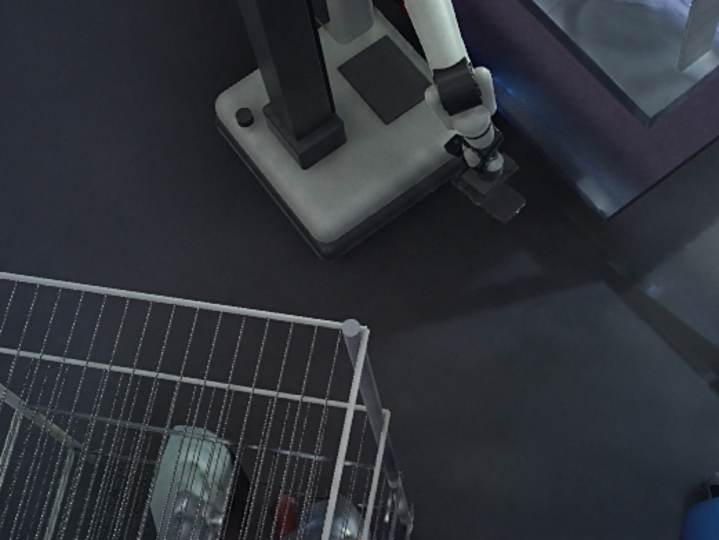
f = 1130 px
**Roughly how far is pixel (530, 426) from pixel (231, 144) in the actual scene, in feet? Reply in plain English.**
Roughly 3.3 feet in a straight line.

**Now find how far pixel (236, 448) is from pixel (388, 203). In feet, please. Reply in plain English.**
I get 2.2 feet.

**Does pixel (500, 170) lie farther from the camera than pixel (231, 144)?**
no

